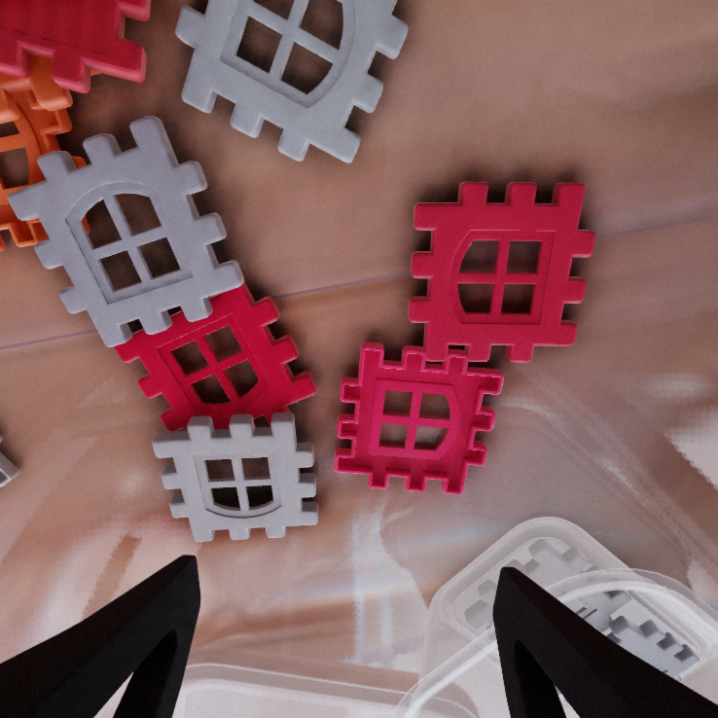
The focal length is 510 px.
[request] Say the depth of the spot at pixel (x=268, y=135).
Options: 6.0 inches | 3.6 inches | 9.9 inches | 2.2 inches
[reply] 6.0 inches
[request] Estimate the camera's range to the spot at pixel (x=406, y=46).
Options: 1.4 inches | 2.8 inches | 5.8 inches
[reply] 5.8 inches
[request] Estimate depth: the spot at pixel (x=407, y=212).
Options: 6.3 inches | 2.2 inches | 4.4 inches | 3.1 inches
[reply] 6.3 inches
[request] Check whether the spot at pixel (x=397, y=544) lies at a greater depth than the spot at pixel (x=615, y=200).
Options: No | Yes
[reply] Yes
[request] How far off is the spot at pixel (x=454, y=447) from whoever took this picture?
Options: 14.2 inches | 7.2 inches
[reply] 7.2 inches
[request] How far back from the lens is the spot at pixel (x=532, y=496)?
Options: 7.6 inches | 3.7 inches
[reply] 7.6 inches
[request] Work out how far the spot at pixel (x=406, y=46) is from the spot at pixel (x=454, y=447).
Options: 4.9 inches | 7.4 inches | 11.4 inches
[reply] 4.9 inches
